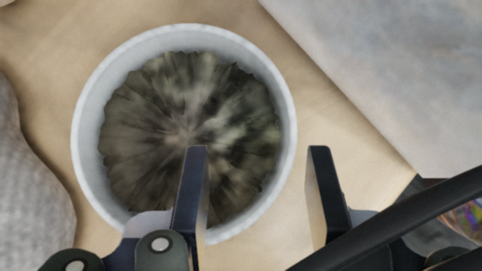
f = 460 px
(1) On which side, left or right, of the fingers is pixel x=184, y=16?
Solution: Left
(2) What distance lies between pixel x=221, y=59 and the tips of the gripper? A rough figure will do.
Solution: 0.06 m
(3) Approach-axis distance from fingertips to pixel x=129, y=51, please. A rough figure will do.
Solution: 0.04 m
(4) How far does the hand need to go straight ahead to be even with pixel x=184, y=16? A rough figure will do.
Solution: 0.11 m
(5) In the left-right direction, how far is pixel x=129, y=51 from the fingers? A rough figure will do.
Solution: Left by 0.05 m
